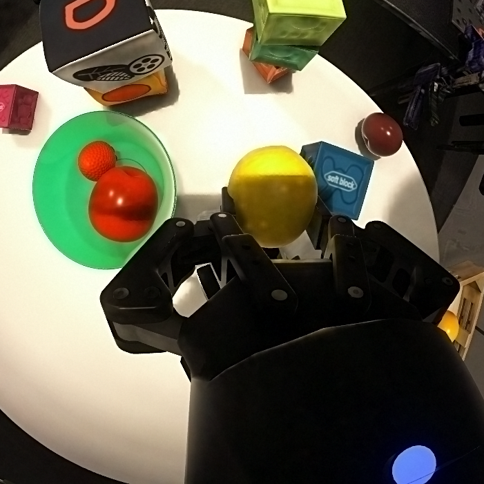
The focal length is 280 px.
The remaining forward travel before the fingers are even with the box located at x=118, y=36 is 22 mm.
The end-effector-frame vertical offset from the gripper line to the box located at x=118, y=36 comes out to 107 mm up.
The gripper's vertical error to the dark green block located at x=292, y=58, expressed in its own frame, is 98 mm up.
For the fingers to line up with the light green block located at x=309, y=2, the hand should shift 28 mm right.
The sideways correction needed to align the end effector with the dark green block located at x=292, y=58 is 36 mm right.
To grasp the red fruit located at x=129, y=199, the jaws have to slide left.
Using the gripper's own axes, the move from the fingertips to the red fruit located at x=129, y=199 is 114 mm left, 30 mm down and 66 mm forward.
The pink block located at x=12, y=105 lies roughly 316 mm from the fingertips.
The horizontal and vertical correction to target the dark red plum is 146 mm right and 38 mm up.
